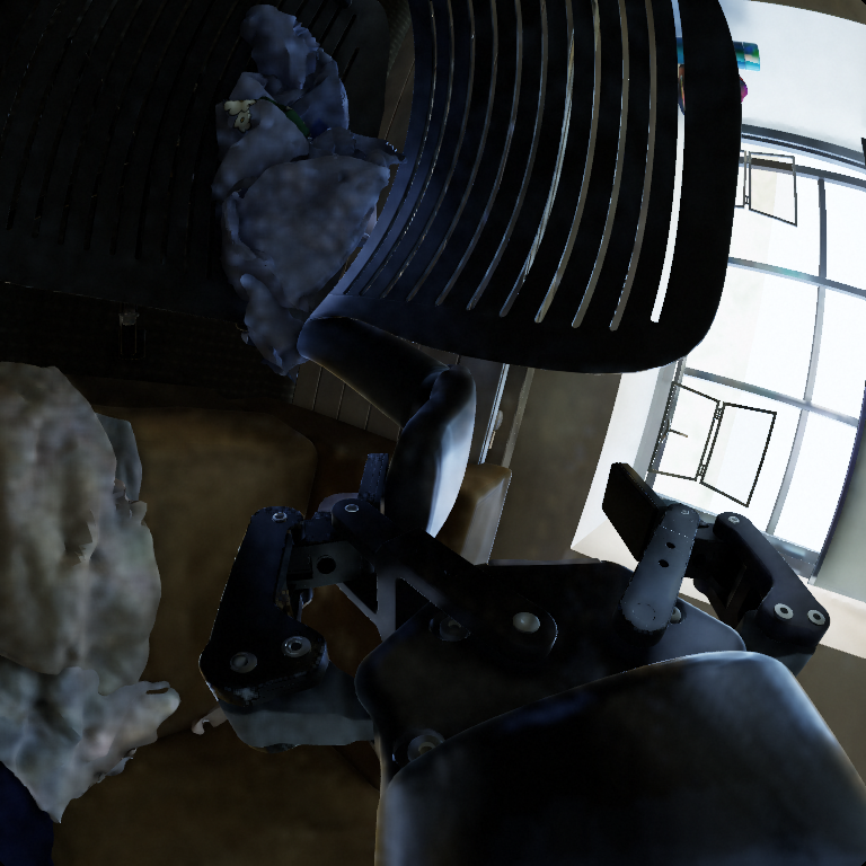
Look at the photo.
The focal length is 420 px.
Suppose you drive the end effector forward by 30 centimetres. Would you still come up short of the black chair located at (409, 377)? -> No.
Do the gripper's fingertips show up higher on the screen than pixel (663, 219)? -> No.
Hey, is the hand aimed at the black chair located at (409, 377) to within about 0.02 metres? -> No.
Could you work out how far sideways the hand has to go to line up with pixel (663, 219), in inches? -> Right 6.4 inches.
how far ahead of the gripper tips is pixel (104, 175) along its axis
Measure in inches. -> Roughly 6.2 inches.
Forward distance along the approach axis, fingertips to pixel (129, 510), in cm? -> Roughly 10.8 centimetres.
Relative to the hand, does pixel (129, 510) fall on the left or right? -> Left.
